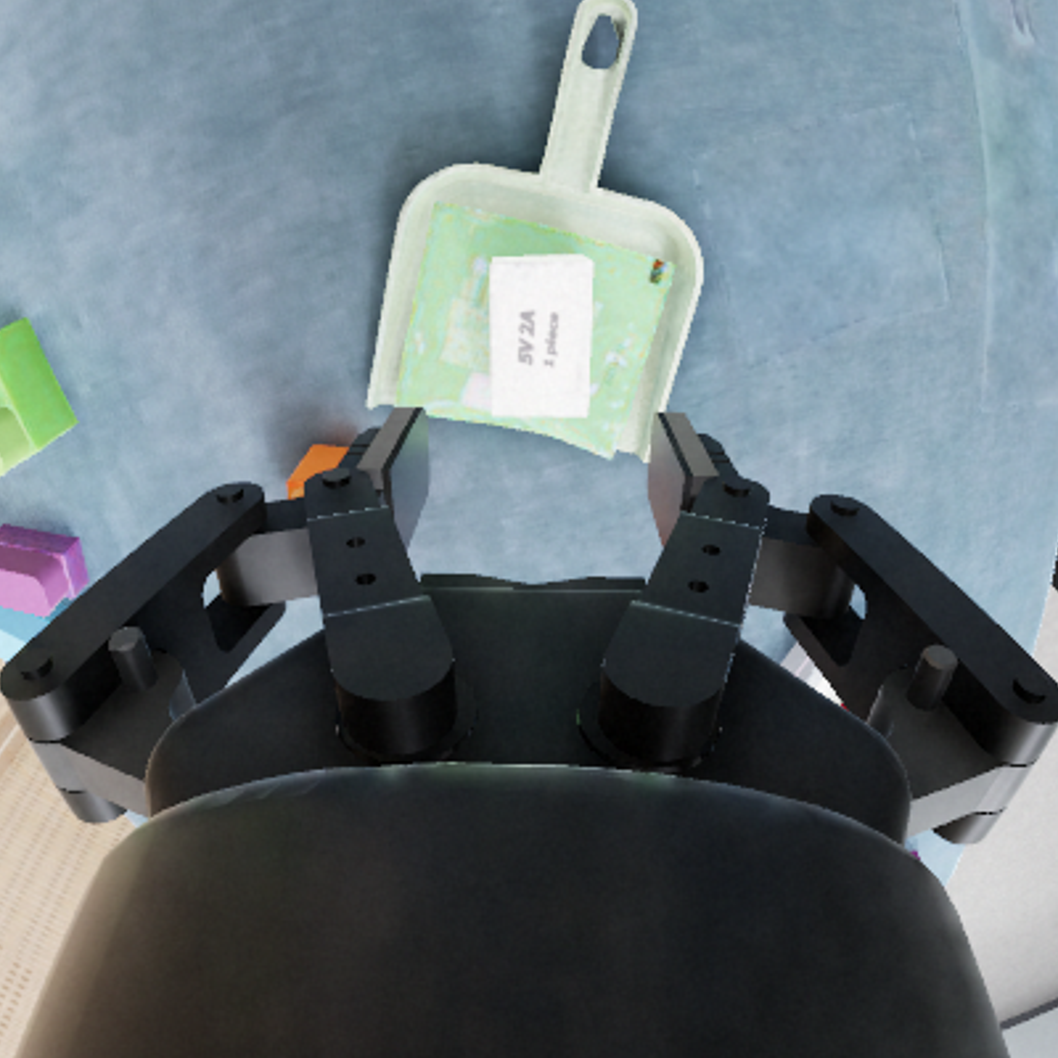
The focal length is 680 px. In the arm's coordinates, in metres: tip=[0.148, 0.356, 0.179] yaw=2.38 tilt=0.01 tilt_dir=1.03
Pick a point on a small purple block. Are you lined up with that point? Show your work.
Small purple block: pixel (11, 556)
Where the gripper would land: (541, 342)
Gap right in the picture: about -0.296 m
Gap up in the picture: about -0.111 m
Picture right, in the arm's axes = (cos(yaw), sin(yaw)) = (cos(2.38), sin(2.38)) = (-0.724, 0.690)
Picture up, in the arm's axes = (-sin(yaw), cos(yaw)) = (-0.690, -0.724)
Move = gap right * picture right + gap up * picture up = -0.296 * (-0.724, 0.690) + (-0.111) * (-0.690, -0.724) = (0.291, -0.124) m
New position = tip + move = (0.148, 0.356) + (0.291, -0.124) = (0.439, 0.232) m
Distance to move = sqrt(0.291^2 + (-0.124)^2) = 0.316 m
Lined up (within 0.02 m)? 0.316 >= 0.02, so no
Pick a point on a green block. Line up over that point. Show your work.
Green block: pixel (9, 403)
Where the gripper would land: (541, 342)
Gap right in the picture: about -0.249 m
Gap up in the picture: about -0.017 m
Picture right, in the arm's axes = (cos(yaw), sin(yaw)) = (cos(2.38), sin(2.38)) = (-0.724, 0.690)
Picture up, in the arm's axes = (-sin(yaw), cos(yaw)) = (-0.690, -0.724)
Move = gap right * picture right + gap up * picture up = -0.249 * (-0.724, 0.690) + (-0.017) * (-0.690, -0.724) = (0.192, -0.160) m
New position = tip + move = (0.148, 0.356) + (0.192, -0.160) = (0.340, 0.196) m
Distance to move = sqrt(0.192^2 + (-0.160)^2) = 0.250 m
Lined up to begin with (within 0.02 m)? 0.250 >= 0.02, so no
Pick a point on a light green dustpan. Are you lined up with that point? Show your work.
Light green dustpan: pixel (591, 96)
Where the gripper would land: (541, 342)
Gap right in the picture: about 0.015 m
Gap up in the picture: about 0.090 m
Picture right, in the arm's axes = (cos(yaw), sin(yaw)) = (cos(2.38), sin(2.38)) = (-0.724, 0.690)
Picture up, in the arm's axes = (-sin(yaw), cos(yaw)) = (-0.690, -0.724)
Move = gap right * picture right + gap up * picture up = 0.015 * (-0.724, 0.690) + 0.090 * (-0.690, -0.724) = (-0.073, -0.055) m
New position = tip + move = (0.148, 0.356) + (-0.073, -0.055) = (0.075, 0.301) m
Distance to move = sqrt((-0.073)^2 + (-0.055)^2) = 0.091 m
Lined up (within 0.02 m)? 0.091 >= 0.02, so no
